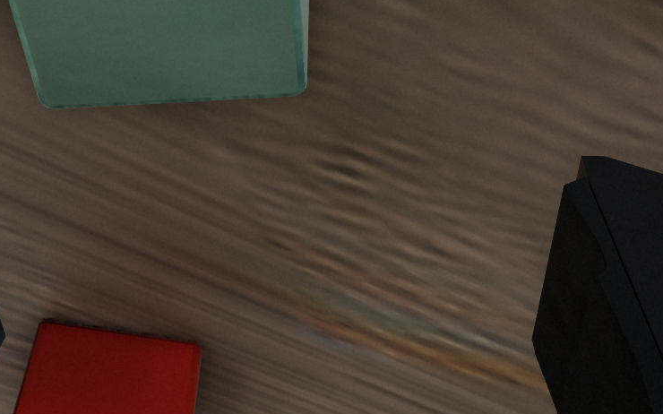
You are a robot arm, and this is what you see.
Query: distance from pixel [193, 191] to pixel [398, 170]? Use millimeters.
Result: 32 millimetres
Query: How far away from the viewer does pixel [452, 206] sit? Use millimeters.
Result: 159 millimetres
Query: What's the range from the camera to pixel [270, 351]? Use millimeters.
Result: 183 millimetres
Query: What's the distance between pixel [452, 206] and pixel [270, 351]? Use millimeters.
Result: 47 millimetres
